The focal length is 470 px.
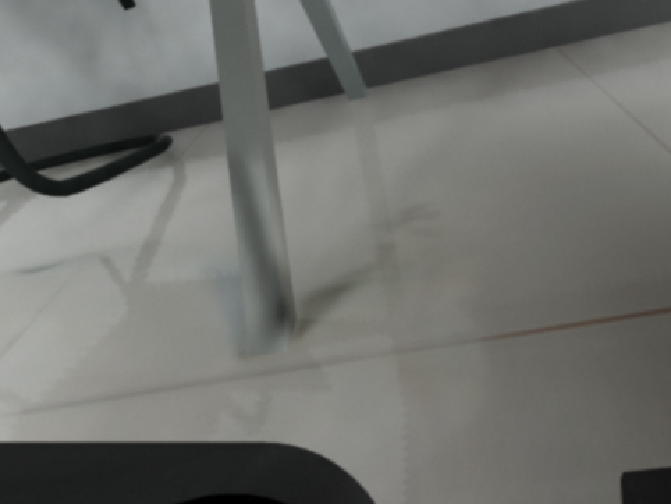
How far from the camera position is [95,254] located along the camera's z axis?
0.755 meters

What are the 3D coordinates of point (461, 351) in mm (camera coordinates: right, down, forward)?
(115, 84, 379)

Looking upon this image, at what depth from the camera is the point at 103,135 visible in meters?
1.220

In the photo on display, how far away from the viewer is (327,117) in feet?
3.150

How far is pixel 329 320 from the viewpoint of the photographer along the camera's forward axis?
0.467m

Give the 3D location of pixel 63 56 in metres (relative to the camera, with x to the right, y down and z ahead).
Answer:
(-0.550, -0.423, 1.127)

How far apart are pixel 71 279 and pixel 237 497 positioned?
0.766 meters

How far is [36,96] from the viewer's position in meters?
1.195

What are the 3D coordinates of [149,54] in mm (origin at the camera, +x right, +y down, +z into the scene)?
(-369, -427, 1095)

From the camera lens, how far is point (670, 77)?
658mm

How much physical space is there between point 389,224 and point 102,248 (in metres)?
0.445

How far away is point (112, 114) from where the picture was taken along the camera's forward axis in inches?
46.61

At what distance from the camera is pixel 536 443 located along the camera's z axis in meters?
0.296

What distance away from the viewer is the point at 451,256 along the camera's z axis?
0.482 m

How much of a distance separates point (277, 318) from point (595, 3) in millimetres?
918
